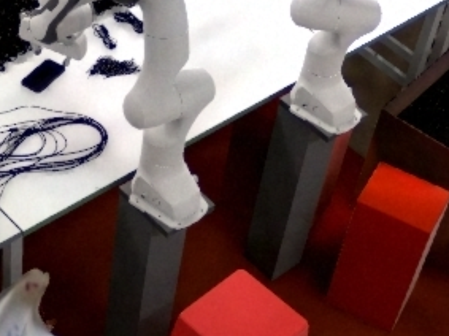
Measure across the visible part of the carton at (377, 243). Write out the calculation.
Real size ≈ 25.0 cm
Opposite edges: (347, 231), (423, 262)
Size in the image = √((423 − 347)² + (262 − 231)²) = 82 px
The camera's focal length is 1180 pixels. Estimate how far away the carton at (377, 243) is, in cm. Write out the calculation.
Distance = focal length × real size / size in the image = 1180 × 25.0 / 82 = 359.8 cm
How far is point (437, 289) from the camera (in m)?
4.070
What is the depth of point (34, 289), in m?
3.094
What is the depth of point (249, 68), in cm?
362.4
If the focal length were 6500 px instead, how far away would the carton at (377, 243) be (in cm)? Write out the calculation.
Distance = focal length × real size / size in the image = 6500 × 25.0 / 82 = 1981.7 cm
